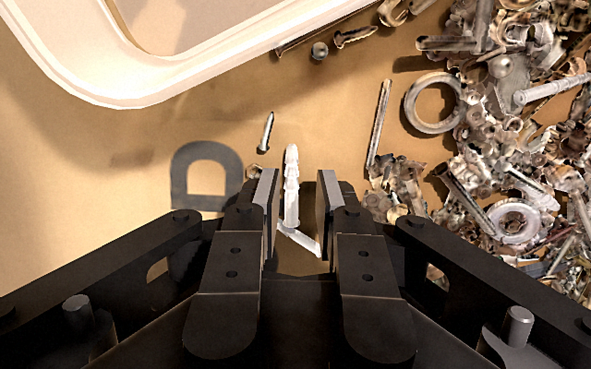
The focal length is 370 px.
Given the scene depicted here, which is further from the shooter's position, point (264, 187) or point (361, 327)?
point (264, 187)

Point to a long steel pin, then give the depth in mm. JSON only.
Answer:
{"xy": [379, 116], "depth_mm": 158}

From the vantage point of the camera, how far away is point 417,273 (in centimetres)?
11.2

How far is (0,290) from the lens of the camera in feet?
0.649

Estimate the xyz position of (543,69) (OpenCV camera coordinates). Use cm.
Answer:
(9.6, -4.5, 14.5)

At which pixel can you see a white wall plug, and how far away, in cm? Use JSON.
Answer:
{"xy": [291, 174], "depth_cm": 16.5}

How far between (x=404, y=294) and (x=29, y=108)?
168mm

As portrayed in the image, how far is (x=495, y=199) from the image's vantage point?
17.9 cm

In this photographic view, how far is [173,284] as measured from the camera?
0.371 feet

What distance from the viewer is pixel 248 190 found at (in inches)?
5.63

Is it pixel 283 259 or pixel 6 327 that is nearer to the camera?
pixel 6 327

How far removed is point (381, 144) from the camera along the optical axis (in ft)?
0.546

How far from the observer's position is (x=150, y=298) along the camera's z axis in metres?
0.107

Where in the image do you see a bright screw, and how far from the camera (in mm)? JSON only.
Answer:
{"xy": [266, 138], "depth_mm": 160}

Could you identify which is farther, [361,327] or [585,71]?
[585,71]

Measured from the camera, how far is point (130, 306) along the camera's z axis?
0.094m

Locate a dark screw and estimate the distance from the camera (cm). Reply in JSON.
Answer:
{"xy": [343, 38], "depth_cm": 14.3}

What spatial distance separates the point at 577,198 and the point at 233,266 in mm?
166

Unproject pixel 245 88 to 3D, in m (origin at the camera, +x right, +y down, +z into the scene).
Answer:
(-0.021, -0.040, 0.155)

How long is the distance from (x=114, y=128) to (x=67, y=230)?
0.061m

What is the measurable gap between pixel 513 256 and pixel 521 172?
0.047 meters
